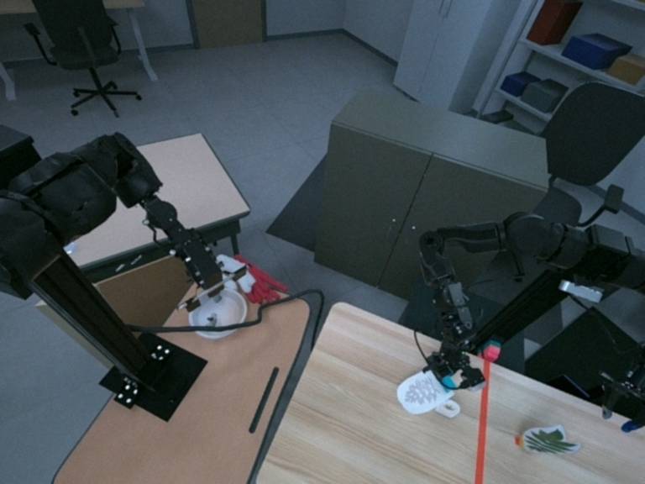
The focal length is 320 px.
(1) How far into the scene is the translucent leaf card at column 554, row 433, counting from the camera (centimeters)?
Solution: 78.8 centimeters.
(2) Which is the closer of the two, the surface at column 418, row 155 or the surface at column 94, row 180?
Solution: The surface at column 94, row 180.
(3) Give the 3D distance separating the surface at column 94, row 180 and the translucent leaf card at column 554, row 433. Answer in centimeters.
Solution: 109.0 centimeters.
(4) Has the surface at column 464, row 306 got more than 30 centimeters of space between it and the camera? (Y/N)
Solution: Y.
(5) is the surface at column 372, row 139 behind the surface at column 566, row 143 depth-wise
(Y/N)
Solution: N.
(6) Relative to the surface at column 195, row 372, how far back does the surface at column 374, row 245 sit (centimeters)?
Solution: 85.6 centimeters.
